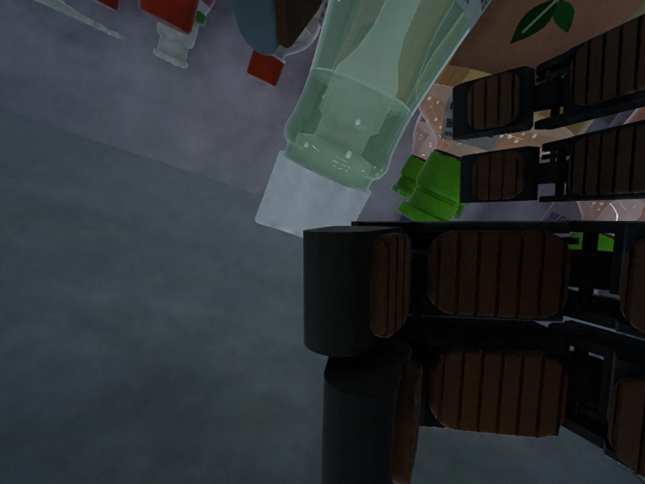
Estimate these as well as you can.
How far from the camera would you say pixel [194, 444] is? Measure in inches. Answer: Pixel [194, 444] sits about 3 inches away.
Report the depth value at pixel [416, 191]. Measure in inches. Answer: Close to 7 inches.
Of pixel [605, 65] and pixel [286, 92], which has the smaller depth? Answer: I'd say pixel [605, 65].
